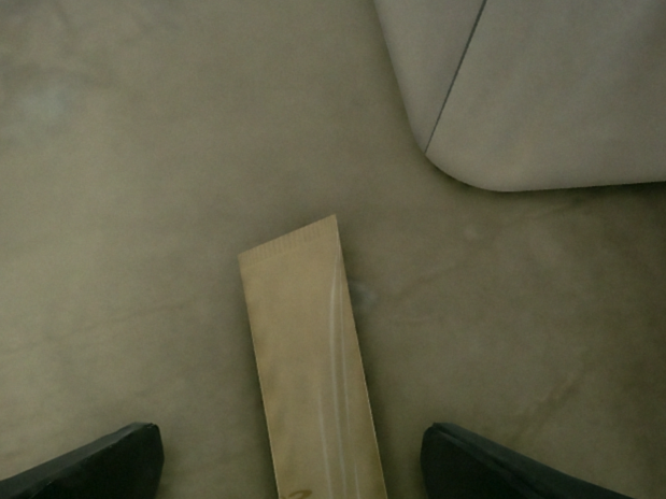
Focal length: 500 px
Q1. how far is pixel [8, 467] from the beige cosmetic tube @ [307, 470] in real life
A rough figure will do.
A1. 7 cm.

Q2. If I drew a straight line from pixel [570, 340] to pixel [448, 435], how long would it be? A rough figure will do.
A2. 5 cm.

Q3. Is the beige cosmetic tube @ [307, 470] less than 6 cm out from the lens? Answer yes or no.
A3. No.

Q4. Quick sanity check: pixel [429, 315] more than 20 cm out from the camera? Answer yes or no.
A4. No.

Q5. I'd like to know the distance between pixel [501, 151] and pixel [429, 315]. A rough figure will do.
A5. 5 cm.

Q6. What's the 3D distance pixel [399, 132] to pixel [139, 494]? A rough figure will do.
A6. 12 cm.

